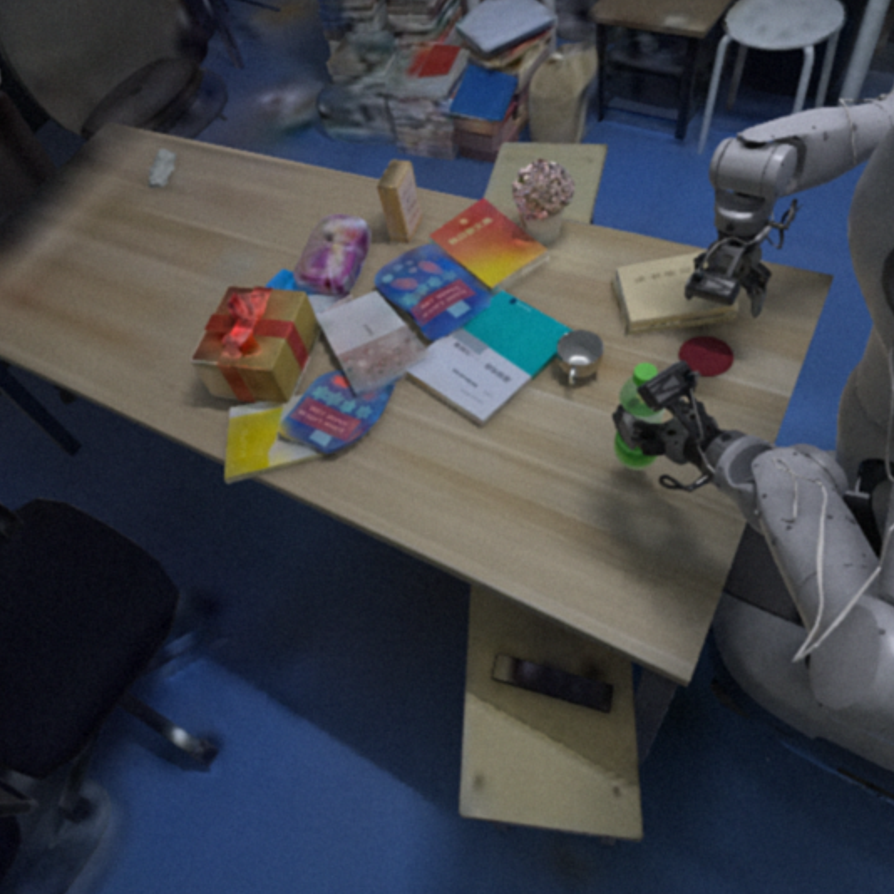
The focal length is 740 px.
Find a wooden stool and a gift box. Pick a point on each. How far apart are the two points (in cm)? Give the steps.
Wooden stool: pixel (511, 750), depth ≈ 127.7 cm
Gift box: pixel (248, 355), depth ≈ 139.0 cm
Gap across the image ≈ 82.9 cm
Depth gap = 139.0 - 127.7 = 11.3 cm
Total distance = sqrt(gap across the image^2 + depth gap^2) = sqrt(82.9^2 + 11.3^2) = 83.7 cm
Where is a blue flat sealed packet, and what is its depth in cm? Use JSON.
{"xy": [429, 300], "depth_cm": 149.6}
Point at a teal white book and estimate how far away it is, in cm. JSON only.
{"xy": [479, 372], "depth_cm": 138.0}
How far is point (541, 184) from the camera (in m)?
1.44
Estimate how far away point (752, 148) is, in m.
1.08
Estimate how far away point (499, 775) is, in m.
1.26
